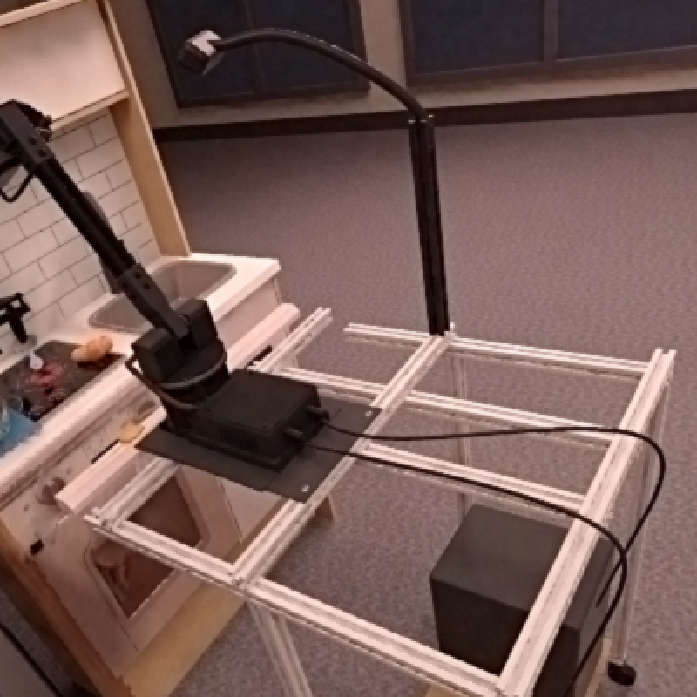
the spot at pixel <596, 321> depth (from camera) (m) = 2.0
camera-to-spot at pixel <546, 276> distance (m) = 2.3
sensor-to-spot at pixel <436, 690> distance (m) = 1.0
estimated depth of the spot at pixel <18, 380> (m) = 1.0
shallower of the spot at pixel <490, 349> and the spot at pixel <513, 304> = spot at pixel <490, 349>
